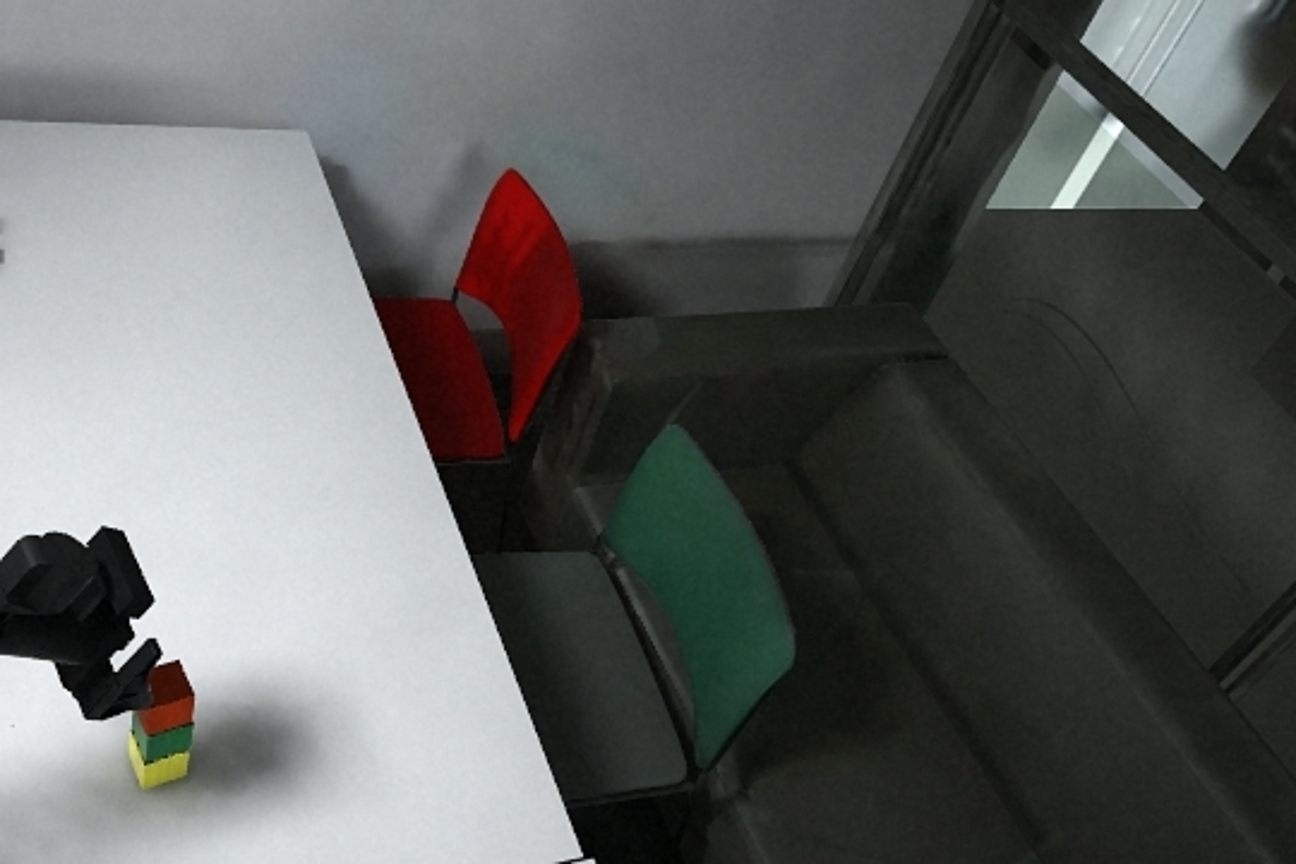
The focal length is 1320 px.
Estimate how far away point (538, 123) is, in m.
2.768
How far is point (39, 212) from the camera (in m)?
2.115
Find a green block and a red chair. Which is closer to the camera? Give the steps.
Green block: at (183, 733), depth ≈ 142.6 cm
Red chair: at (534, 248), depth ≈ 244.1 cm
Compare the depths: 142.6 < 244.1
Closer to the camera: green block
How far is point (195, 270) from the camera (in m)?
2.111
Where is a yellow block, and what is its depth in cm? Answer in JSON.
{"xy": [162, 774], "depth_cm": 145.8}
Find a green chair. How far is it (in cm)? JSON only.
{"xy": [610, 704], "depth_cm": 209.0}
